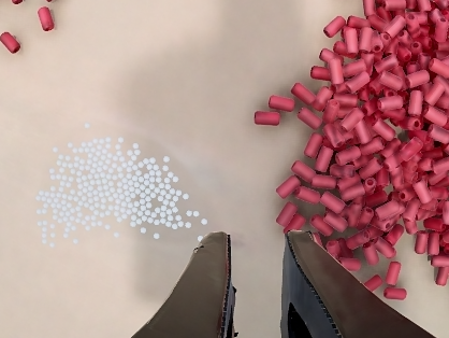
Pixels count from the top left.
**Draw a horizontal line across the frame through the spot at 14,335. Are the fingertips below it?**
nope

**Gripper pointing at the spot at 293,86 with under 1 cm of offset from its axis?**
nope

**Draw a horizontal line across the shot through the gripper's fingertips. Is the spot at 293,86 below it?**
nope

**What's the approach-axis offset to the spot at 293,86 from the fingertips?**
10.9 cm

